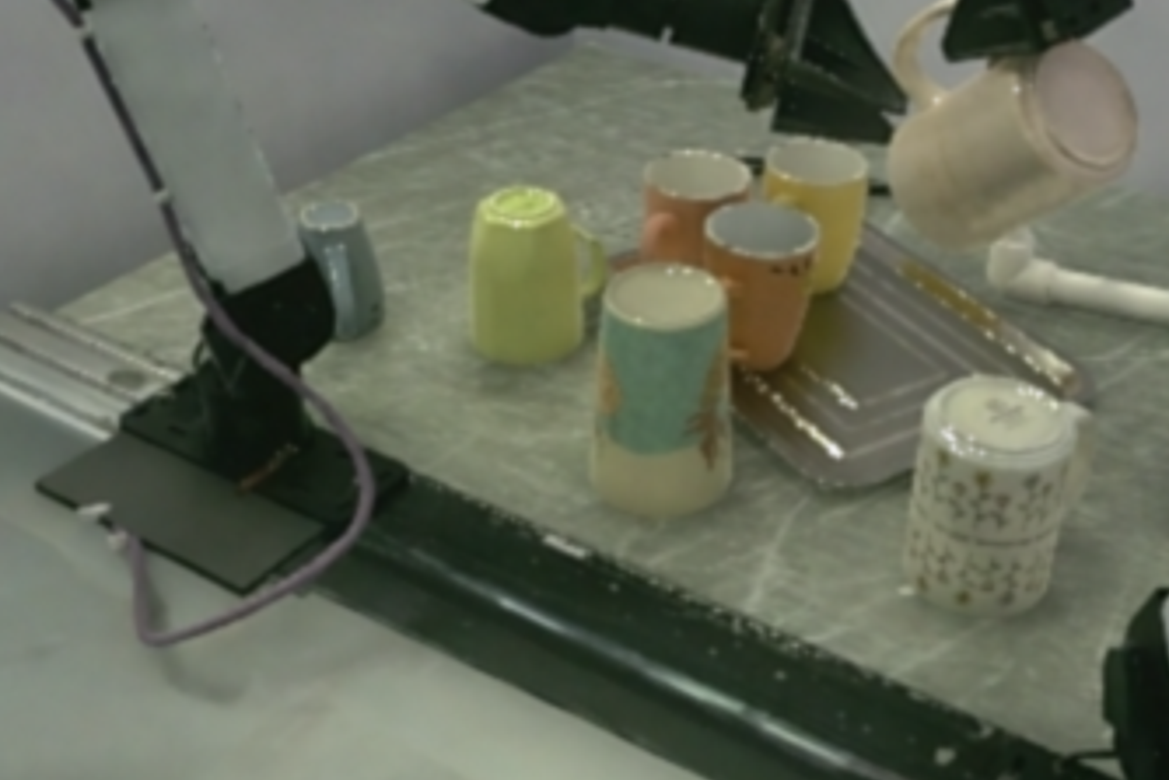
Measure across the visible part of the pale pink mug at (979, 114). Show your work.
Actual span ≈ 13.3 cm
Edge pixels: (885, 162), (1102, 54)
Span in the image = √((1102 - 885)² + (162 - 54)²) = 242 px
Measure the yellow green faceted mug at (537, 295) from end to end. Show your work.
Actual span ≈ 12.6 cm
Edge pixels: (537, 189), (537, 363)
Span in the image = 363 - 189 = 174 px
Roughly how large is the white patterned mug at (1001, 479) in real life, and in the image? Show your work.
Actual span ≈ 14.2 cm
Edge pixels: (978, 618), (1018, 381)
Span in the image = √((1018 - 978)² + (618 - 381)²) = 240 px
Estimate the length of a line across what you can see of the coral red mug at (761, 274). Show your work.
Actual span ≈ 12.3 cm
Edge pixels: (761, 203), (761, 370)
Span in the image = 370 - 203 = 167 px
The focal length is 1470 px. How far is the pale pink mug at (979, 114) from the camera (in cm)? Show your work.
Distance = focal length × actual span / span in the image = 1470 × 13.3 / 242 = 80.8 cm
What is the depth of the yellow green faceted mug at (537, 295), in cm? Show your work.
Distance = focal length × actual span / span in the image = 1470 × 12.6 / 174 = 106.4 cm
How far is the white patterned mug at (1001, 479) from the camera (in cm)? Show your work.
Distance = focal length × actual span / span in the image = 1470 × 14.2 / 240 = 87.0 cm
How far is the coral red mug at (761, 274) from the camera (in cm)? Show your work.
Distance = focal length × actual span / span in the image = 1470 × 12.3 / 167 = 108.3 cm
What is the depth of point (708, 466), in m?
0.93
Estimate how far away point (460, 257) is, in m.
1.21
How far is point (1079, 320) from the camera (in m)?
1.17
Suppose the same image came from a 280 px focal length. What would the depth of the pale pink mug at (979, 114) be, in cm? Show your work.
Distance = focal length × actual span / span in the image = 280 × 13.3 / 242 = 15.4 cm
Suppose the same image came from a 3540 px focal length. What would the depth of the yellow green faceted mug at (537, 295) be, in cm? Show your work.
Distance = focal length × actual span / span in the image = 3540 × 12.6 / 174 = 256.3 cm
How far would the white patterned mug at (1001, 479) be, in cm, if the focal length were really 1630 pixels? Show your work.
Distance = focal length × actual span / span in the image = 1630 × 14.2 / 240 = 96.4 cm
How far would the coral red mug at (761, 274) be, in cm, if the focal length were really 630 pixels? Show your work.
Distance = focal length × actual span / span in the image = 630 × 12.3 / 167 = 46.4 cm
